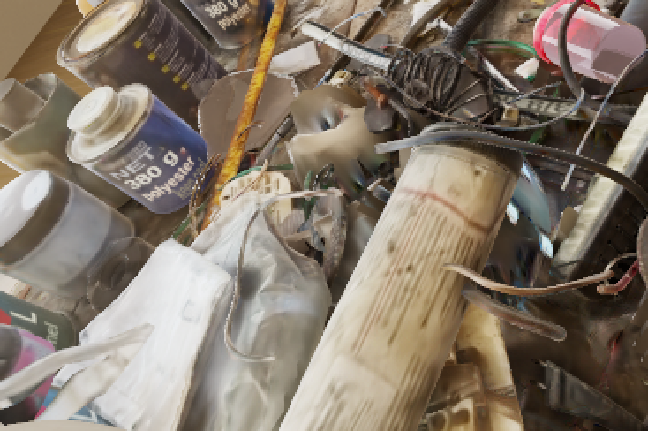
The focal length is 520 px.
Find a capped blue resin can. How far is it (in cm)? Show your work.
Position in the image: (145, 147)
Edge pixels: (118, 187), (168, 108)
Span in pixels = sqrt((168 - 118)^2 + (187 - 108)^2) = 93 px
True span: about 8.1 cm
Depth = focal length * true span / span in pixels = 520 * 8.1 / 93 = 45.3 cm
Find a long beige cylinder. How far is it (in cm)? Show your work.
Position in the image: (380, 352)
Edge pixels: (333, 311), (444, 362)
Span in pixels = sqrt((444 - 333)^2 + (362 - 311)^2) = 122 px
True span: about 5.5 cm
Depth = focal length * true span / span in pixels = 520 * 5.5 / 122 = 23.4 cm
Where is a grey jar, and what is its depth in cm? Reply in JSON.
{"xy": [90, 232], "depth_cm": 44.2}
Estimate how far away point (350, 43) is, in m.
0.421
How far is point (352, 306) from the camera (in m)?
0.229
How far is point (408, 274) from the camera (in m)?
0.224
